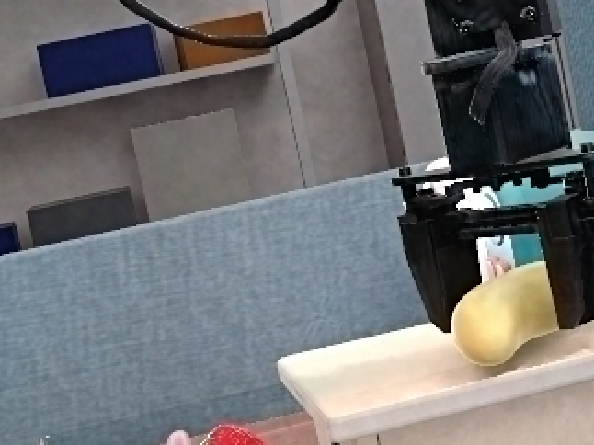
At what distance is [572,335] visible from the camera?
2.137 ft

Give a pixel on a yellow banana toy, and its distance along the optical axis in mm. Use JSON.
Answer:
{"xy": [523, 293], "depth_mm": 633}

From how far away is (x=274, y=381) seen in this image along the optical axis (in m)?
1.172

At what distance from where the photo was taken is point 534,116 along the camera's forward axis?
0.639 metres

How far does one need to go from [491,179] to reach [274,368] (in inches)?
22.12

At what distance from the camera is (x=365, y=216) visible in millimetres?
1205

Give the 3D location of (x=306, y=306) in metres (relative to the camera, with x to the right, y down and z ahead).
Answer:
(0.007, 0.059, 1.186)

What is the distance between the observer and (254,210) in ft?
3.928

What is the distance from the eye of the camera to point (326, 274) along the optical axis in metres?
1.192

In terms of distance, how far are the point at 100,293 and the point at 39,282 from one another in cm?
4.3

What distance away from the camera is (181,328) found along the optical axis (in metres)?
1.173

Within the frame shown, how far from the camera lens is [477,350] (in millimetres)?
604

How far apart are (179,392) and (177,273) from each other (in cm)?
8.4

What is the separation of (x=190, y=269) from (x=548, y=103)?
0.569 metres

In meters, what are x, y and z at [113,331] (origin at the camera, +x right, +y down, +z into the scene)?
(-0.128, 0.076, 1.167)
